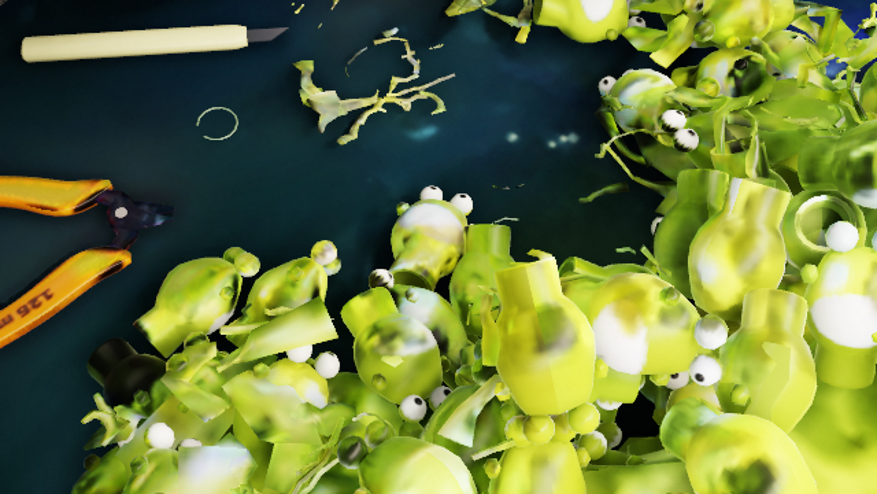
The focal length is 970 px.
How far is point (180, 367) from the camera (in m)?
0.369
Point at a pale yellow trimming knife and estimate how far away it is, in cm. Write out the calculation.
Location: (158, 43)
Edges: (22, 50), (282, 33)
Apparent size = sqrt((282 - 22)**2 + (50 - 33)**2) = 261 px
True size ~ 13.0 cm
Distance from the camera = focal length * true size / apparent size = 970 * 13.0 / 261 = 48.3 cm
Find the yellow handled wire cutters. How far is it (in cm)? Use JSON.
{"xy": [65, 280], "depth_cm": 42.6}
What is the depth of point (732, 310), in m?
0.332
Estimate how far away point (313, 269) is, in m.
0.409
